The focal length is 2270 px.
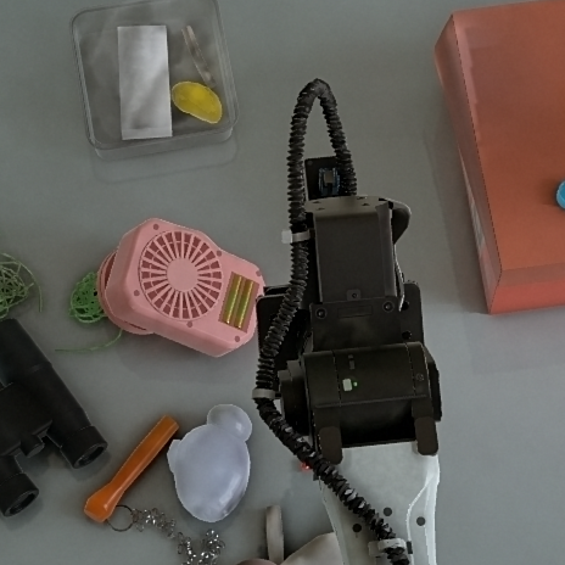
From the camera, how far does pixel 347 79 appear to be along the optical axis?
1.80 meters

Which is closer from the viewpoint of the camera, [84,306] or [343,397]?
[343,397]

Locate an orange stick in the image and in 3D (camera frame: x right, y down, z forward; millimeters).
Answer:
(93,508), at (-137, 164, 1651)

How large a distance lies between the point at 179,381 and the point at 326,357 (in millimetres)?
483

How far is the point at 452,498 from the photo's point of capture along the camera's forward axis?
167.6 cm

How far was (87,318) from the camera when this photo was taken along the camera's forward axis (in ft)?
5.66

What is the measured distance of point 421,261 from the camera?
1.74m

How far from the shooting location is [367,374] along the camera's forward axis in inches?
48.23

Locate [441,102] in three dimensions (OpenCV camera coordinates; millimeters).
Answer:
(126, -142, 1793)

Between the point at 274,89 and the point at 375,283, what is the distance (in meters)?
0.55

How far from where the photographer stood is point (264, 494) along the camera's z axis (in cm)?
167.6

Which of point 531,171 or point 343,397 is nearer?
point 343,397

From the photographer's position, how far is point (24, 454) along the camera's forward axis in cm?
165.6

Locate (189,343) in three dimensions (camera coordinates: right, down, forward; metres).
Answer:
(-0.069, 0.045, 1.681)

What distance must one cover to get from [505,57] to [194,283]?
285mm

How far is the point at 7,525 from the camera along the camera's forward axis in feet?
5.47

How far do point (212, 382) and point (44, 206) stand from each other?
19.5cm

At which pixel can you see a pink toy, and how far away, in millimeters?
(173, 281), 1658 millimeters
